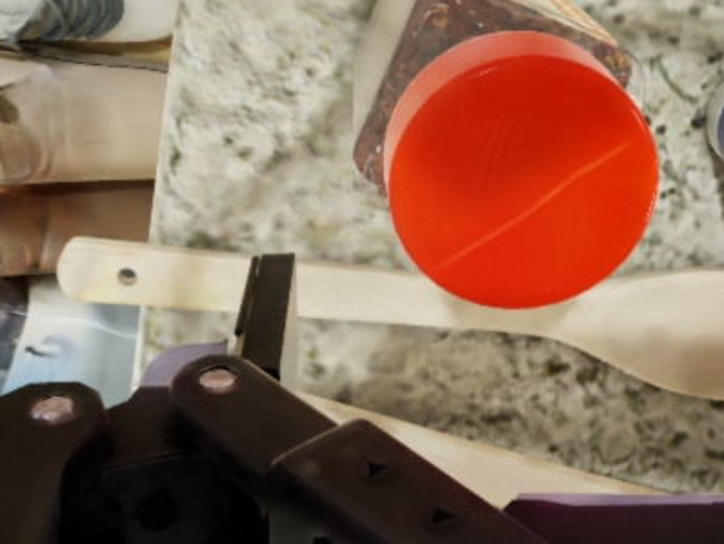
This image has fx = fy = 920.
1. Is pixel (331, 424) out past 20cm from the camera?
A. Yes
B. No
B
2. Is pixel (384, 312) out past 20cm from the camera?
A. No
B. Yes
B
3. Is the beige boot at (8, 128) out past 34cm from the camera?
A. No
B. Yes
B
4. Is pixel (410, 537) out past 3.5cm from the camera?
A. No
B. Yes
B
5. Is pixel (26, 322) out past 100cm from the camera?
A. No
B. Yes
A
